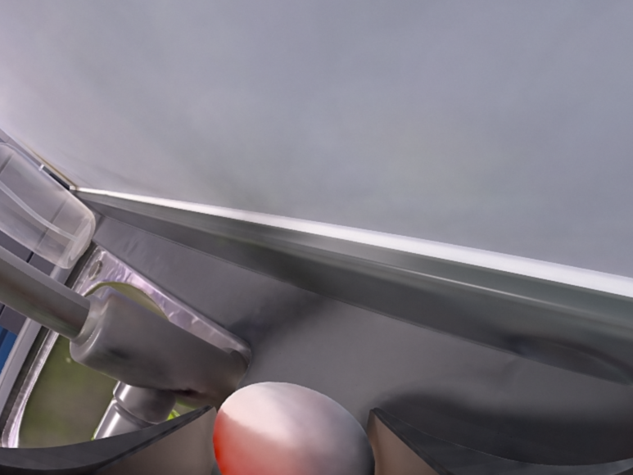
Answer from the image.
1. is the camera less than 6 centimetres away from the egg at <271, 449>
No.
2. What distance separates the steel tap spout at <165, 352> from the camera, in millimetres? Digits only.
182
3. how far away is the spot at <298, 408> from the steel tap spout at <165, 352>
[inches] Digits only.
4.6
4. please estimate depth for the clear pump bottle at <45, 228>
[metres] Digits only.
0.456
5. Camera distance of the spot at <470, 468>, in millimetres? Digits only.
48
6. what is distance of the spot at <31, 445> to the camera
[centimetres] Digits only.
41.7
